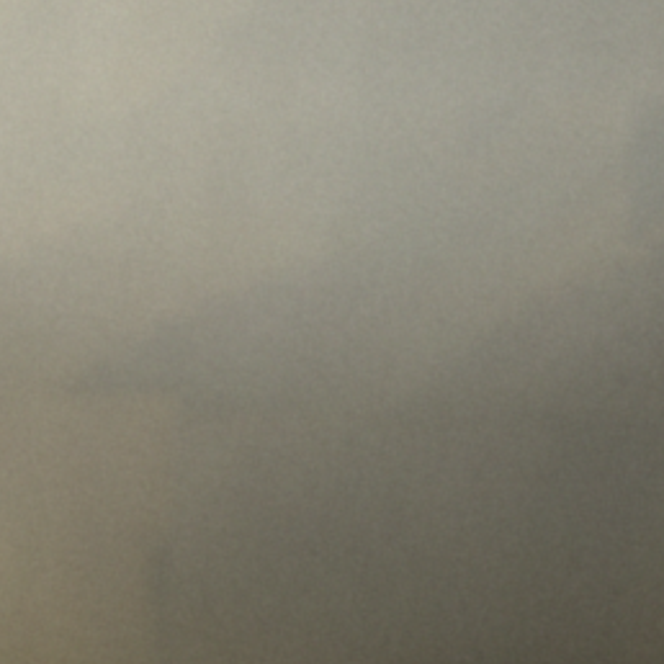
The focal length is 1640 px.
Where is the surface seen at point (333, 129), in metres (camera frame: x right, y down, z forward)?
(0.000, -0.008, 0.063)

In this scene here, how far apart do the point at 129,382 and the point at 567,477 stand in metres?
0.019

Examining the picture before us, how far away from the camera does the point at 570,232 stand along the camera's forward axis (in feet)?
0.215

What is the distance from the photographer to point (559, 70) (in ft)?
0.209

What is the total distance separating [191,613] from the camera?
74mm

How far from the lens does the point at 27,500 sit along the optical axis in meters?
0.072

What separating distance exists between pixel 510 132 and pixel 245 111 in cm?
1.0

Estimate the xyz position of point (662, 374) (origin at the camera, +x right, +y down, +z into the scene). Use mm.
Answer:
(13, 2, 69)

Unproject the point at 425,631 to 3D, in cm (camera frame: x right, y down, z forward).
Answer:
(0.4, 1.3, 7.4)

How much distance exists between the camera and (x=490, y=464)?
69 millimetres

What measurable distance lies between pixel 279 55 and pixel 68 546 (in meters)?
0.025

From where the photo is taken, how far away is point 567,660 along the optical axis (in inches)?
2.99

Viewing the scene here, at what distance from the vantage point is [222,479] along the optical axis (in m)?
0.069

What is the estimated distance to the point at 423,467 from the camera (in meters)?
0.069

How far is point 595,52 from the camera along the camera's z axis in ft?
0.210

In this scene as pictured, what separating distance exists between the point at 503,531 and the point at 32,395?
0.069ft
